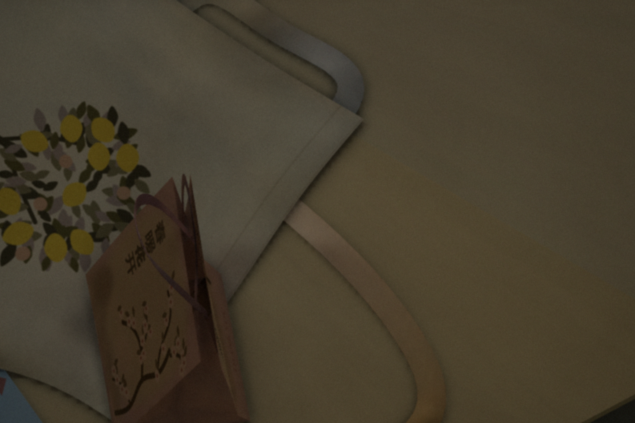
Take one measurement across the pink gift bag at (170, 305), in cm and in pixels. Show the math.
True span ~ 12.0 cm
Opposite edges: (94, 319), (225, 295)
Span in the image = sqrt((225 - 94)**2 + (319 - 295)**2) = 133 px
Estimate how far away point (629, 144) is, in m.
1.654
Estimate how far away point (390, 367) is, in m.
1.561
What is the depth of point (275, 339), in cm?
156.3
